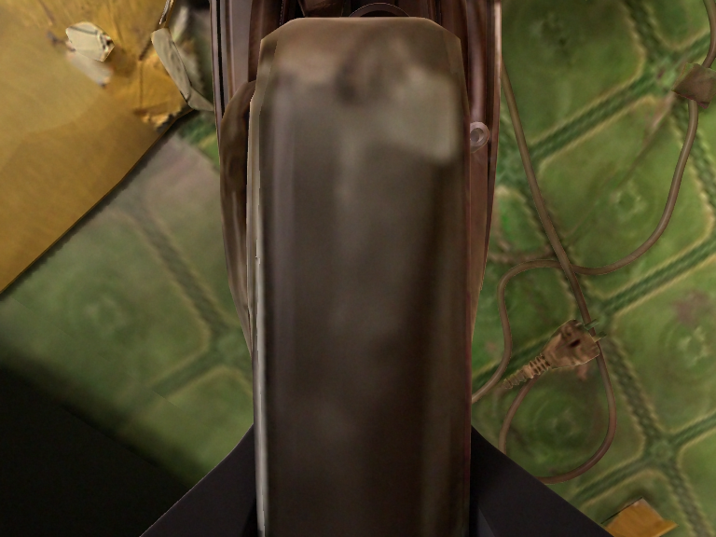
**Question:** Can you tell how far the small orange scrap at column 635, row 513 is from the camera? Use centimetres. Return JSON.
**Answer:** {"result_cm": 41.5}

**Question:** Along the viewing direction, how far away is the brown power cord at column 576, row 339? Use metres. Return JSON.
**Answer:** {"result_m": 0.350}

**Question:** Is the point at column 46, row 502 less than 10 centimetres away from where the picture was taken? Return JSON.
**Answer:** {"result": false}

